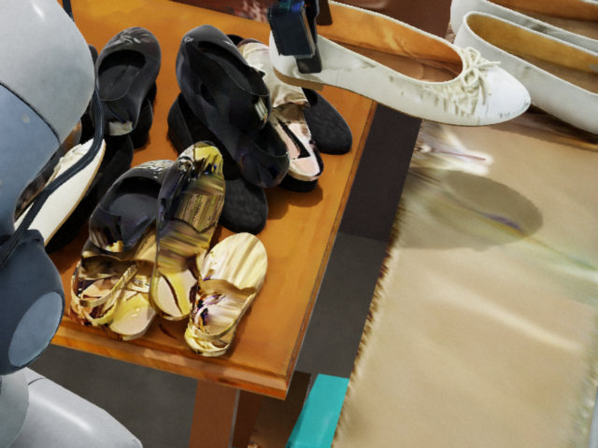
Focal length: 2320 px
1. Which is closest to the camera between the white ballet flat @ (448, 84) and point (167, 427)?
The white ballet flat @ (448, 84) is the nearer one.
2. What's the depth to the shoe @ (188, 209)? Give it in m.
About 2.89 m from the camera.
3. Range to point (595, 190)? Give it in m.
The camera is 2.20 m from point (595, 190).
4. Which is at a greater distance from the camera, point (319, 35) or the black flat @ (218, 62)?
That would be the black flat @ (218, 62).
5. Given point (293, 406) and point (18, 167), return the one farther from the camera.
That would be point (293, 406).
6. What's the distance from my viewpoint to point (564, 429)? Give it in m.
It's roughly 1.96 m from the lens.
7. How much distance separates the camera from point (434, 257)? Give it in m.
2.11 m.
